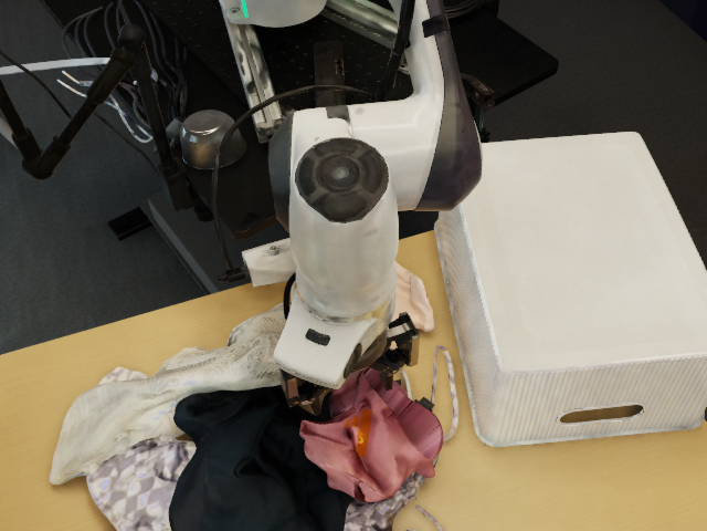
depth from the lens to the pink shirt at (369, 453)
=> 33.3 inches
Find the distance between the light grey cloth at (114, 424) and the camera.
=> 36.3 inches
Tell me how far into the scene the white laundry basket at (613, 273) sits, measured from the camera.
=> 36.5 inches
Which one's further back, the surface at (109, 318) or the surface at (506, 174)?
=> the surface at (109, 318)
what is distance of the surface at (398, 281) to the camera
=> 42.2 inches
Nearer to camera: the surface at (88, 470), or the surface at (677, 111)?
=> the surface at (88, 470)
